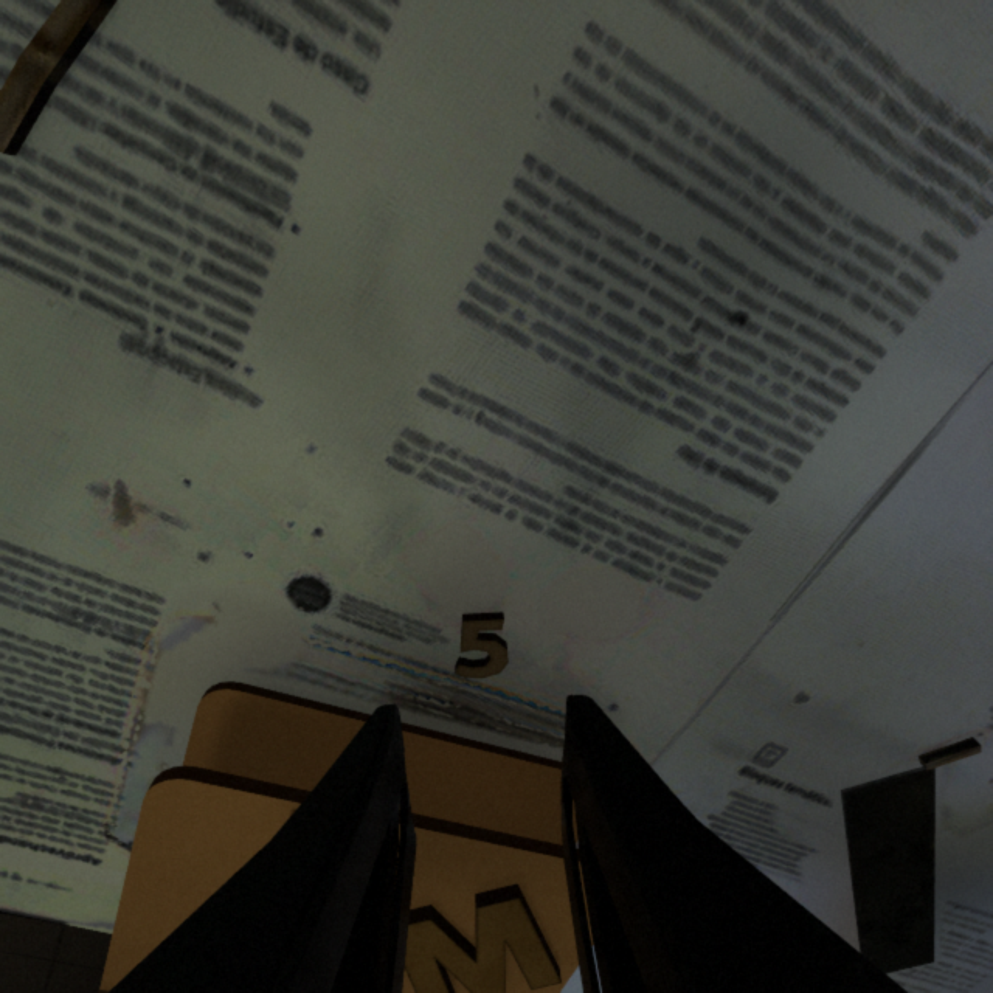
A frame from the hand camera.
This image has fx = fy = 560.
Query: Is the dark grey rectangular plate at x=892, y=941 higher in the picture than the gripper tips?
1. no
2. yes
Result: 1
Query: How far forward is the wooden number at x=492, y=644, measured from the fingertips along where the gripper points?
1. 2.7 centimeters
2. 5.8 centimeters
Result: 1
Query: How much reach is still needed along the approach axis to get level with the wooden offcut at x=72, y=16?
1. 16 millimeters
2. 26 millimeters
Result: 2
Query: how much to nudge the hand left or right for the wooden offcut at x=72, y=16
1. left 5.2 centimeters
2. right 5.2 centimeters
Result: 1
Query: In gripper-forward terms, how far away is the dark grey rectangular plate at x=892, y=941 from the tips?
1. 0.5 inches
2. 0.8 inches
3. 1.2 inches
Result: 3
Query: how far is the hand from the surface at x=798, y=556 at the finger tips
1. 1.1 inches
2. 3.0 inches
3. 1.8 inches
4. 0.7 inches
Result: 2
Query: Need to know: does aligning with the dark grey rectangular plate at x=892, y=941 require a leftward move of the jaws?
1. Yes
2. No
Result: 2
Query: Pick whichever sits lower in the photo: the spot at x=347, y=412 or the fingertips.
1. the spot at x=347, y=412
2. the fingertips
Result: 2
